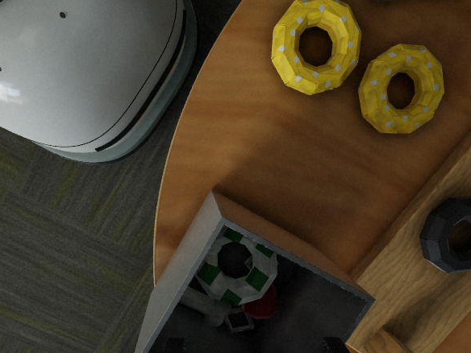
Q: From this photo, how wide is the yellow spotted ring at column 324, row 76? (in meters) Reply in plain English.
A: Measured across, the yellow spotted ring at column 324, row 76 comes to 0.053 m.
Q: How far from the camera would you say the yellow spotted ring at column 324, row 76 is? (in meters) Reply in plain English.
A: The distance from the camera to the yellow spotted ring at column 324, row 76 is 0.171 m.
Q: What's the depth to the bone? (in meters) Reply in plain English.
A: The depth of the bone is 0.194 m.
